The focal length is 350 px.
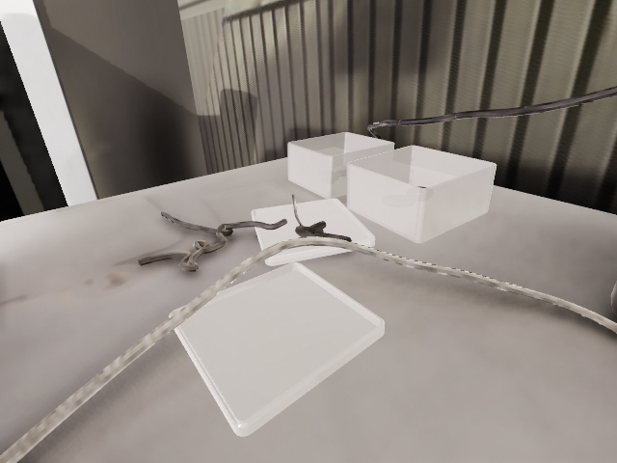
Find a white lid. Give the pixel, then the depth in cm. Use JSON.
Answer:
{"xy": [265, 360], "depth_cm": 10.3}

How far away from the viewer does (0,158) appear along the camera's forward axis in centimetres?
80.3

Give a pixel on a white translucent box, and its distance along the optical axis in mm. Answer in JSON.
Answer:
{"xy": [378, 190], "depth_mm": 177}

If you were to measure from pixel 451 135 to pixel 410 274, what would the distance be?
0.537ft

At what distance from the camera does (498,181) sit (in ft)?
0.810

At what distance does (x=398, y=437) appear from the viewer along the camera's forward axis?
8.3cm

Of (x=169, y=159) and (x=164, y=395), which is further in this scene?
(x=169, y=159)

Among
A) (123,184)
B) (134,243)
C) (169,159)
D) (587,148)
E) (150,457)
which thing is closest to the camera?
(150,457)

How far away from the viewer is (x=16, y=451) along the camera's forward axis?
7.3 cm

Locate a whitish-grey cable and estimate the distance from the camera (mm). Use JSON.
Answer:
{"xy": [103, 377], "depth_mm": 85}

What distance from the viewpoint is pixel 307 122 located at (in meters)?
0.400

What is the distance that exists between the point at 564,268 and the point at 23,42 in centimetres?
55.8

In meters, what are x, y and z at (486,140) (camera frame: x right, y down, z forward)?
(0.124, -0.063, 0.245)

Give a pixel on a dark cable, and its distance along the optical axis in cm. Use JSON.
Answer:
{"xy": [525, 110], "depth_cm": 13.9}

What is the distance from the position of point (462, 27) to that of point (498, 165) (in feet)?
0.312

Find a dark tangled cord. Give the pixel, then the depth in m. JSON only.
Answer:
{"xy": [190, 257], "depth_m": 0.157}

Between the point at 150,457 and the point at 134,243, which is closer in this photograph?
the point at 150,457

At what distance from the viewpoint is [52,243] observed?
0.183 metres

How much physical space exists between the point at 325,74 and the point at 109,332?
31.3 cm

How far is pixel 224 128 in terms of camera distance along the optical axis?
1.912ft

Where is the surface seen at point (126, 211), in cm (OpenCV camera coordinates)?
(-11.3, -1.2, 21.9)

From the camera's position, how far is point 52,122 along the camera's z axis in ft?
1.463
